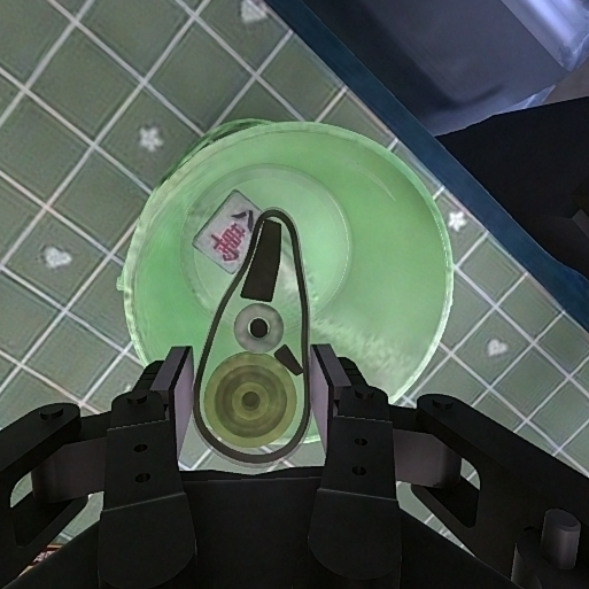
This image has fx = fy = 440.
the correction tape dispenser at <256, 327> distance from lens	15 cm
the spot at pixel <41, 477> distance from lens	10 cm
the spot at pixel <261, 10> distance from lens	26 cm
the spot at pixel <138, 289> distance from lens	19 cm
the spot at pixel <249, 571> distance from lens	6 cm
